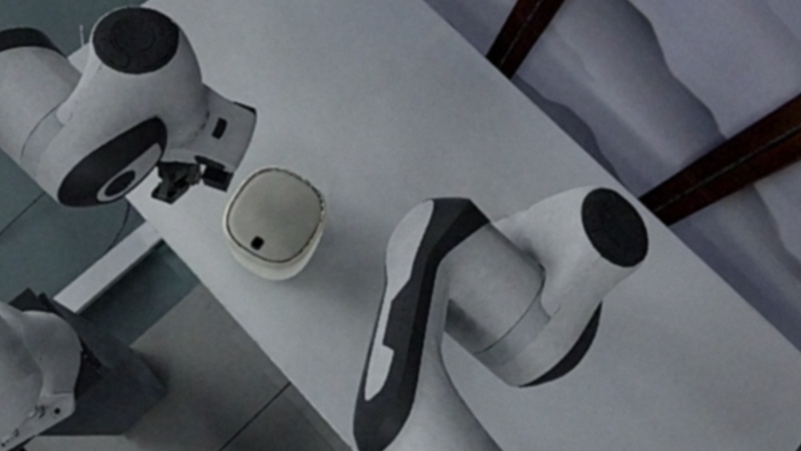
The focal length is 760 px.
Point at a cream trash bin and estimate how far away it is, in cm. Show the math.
Location: (278, 230)
Endpoints: (249, 270), (297, 174)
Apparent span = sqrt((297 - 249)**2 + (270 - 174)**2) = 107 px
Actual span ~ 15.4 cm
Distance from the camera = focal length * actual span / apparent span = 760 * 15.4 / 107 = 109.4 cm
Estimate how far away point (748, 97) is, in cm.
120.2
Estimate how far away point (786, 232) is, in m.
1.293
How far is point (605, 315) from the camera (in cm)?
116.4
